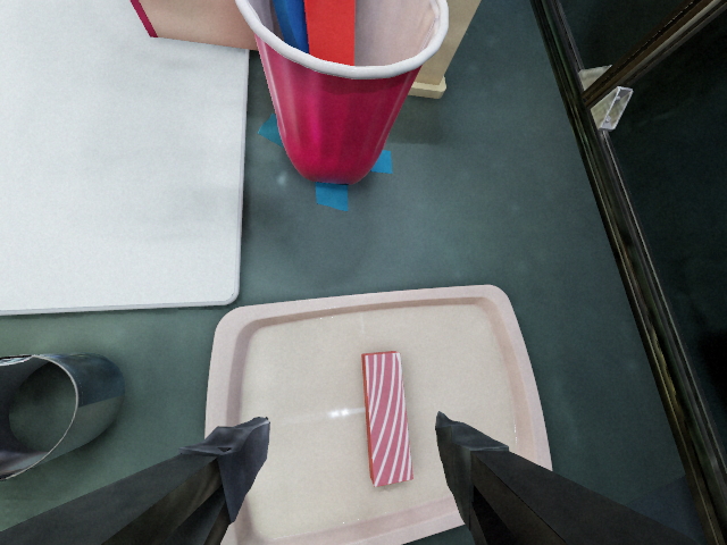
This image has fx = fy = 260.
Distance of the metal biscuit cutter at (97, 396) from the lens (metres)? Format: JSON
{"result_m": 0.135}
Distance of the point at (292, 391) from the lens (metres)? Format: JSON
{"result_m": 0.170}
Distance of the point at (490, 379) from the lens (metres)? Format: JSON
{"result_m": 0.199}
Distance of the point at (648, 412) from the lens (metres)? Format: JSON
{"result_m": 0.223}
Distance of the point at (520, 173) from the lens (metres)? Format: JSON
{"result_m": 0.264}
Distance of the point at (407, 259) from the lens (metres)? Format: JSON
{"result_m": 0.215}
